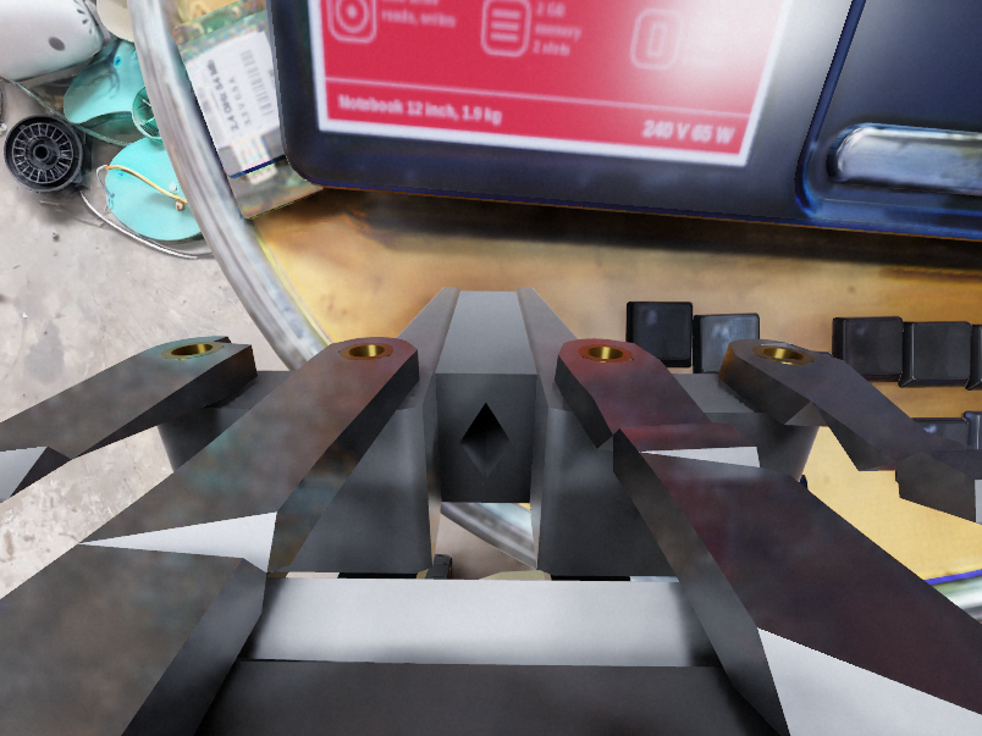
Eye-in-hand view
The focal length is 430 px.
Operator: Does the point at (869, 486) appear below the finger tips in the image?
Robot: yes
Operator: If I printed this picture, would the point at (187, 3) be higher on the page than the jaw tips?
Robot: yes
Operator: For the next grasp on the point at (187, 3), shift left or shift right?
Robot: left
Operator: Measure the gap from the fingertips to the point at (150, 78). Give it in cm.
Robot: approximately 10.6 cm
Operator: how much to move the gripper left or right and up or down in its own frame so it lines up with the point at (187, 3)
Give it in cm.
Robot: left 8.1 cm, up 7.9 cm
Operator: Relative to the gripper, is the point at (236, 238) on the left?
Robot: yes
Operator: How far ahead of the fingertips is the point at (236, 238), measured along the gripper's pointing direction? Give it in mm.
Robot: approximately 11 mm
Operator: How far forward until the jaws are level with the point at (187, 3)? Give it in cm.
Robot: approximately 4.2 cm
